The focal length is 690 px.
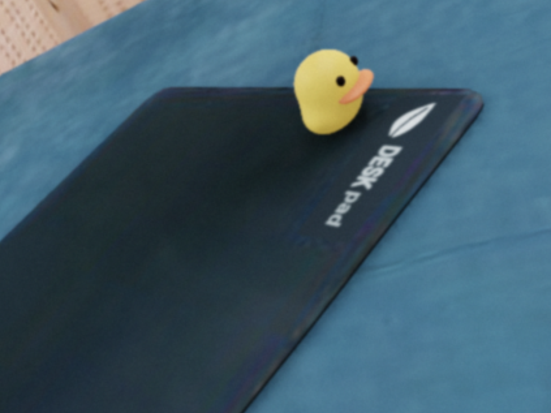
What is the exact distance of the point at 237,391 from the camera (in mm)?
236

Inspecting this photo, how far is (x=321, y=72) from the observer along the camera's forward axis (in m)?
0.315

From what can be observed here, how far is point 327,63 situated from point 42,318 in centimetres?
18.1

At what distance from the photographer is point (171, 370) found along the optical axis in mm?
258

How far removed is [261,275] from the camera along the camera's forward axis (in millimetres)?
278

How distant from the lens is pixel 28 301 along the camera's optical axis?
1.129 feet

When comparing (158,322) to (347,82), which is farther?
(347,82)

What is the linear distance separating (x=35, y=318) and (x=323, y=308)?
15.8 cm

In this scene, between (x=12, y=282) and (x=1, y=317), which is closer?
(x=1, y=317)

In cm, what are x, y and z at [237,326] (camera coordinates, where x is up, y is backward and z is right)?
(-4.6, -26.1, -1.4)

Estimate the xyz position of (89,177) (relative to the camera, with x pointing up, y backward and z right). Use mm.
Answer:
(18, -422, -116)

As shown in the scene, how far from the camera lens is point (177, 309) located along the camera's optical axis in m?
0.285

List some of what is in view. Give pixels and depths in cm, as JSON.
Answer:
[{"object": "yellow chick toy", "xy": [334, 93], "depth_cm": 31.6}]

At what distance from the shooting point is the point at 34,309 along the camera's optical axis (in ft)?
1.101

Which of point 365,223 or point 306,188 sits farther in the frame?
point 306,188

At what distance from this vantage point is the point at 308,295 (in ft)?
0.846

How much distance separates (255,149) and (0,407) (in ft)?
0.572

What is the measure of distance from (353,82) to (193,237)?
10.0 cm
